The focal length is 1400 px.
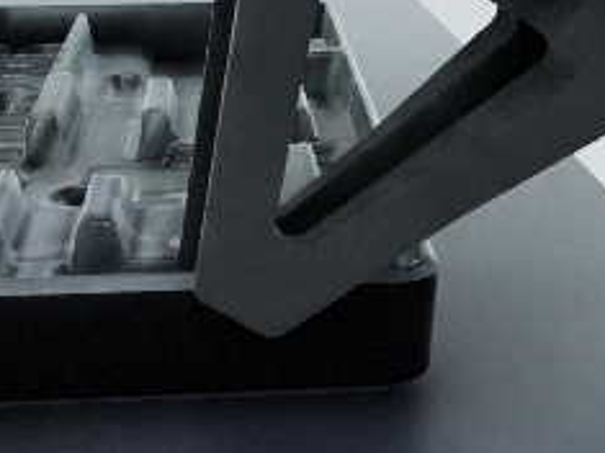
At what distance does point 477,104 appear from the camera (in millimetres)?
208

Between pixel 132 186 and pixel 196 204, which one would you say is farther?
pixel 132 186

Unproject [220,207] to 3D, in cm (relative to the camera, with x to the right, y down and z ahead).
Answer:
(-1.2, -0.3, 19.9)

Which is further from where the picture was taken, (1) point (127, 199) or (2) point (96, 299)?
(1) point (127, 199)

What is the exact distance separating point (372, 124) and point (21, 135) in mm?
83

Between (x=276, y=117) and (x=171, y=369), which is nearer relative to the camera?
(x=276, y=117)

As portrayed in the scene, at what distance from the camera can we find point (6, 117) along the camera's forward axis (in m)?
0.332

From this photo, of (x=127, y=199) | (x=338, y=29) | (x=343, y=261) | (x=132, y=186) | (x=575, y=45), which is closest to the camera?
(x=575, y=45)

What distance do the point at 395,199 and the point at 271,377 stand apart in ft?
0.122

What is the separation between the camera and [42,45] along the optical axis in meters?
0.417

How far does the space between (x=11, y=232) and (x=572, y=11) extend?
112 mm

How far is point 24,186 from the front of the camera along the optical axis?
28.8cm

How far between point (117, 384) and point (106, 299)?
0.047ft

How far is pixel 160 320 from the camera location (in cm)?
21.0

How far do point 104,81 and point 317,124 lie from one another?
8.3 cm

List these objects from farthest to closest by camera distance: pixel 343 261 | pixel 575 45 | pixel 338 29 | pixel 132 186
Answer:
pixel 338 29 → pixel 132 186 → pixel 343 261 → pixel 575 45

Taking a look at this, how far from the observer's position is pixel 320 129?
12.23 inches

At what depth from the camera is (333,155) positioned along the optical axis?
0.301 meters

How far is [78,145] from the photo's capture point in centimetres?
31.6

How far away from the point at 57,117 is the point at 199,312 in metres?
0.106

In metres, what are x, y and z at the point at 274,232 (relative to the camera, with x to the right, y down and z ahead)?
(-0.004, 0.001, 0.200)

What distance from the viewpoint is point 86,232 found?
0.233 meters

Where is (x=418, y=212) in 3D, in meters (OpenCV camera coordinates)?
(0.016, -0.002, 0.198)
